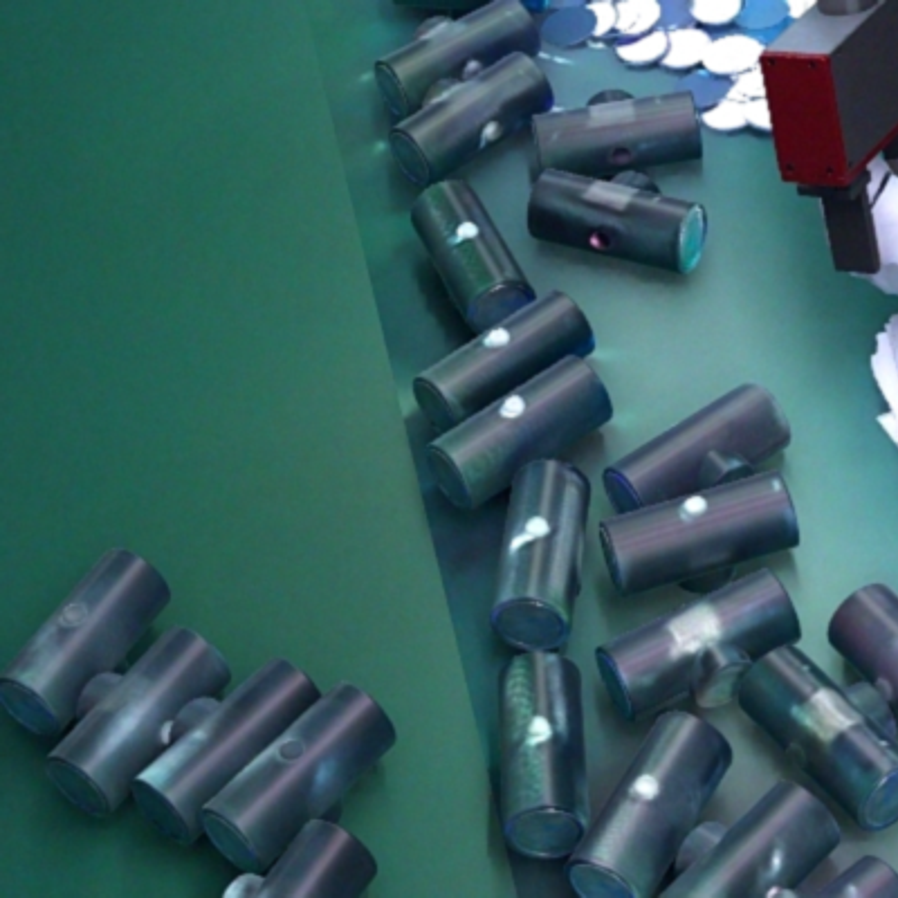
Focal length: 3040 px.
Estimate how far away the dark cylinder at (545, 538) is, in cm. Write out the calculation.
Real size: about 11.8 cm
Endpoints: (527, 650), (558, 460)
Apparent size = sqrt((558 - 527)^2 + (650 - 460)^2) = 193 px
Depth = focal length * real size / apparent size = 3040 * 11.8 / 193 = 185.9 cm
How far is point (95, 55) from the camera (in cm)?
219.7
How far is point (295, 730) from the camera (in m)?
1.674
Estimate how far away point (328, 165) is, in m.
2.090
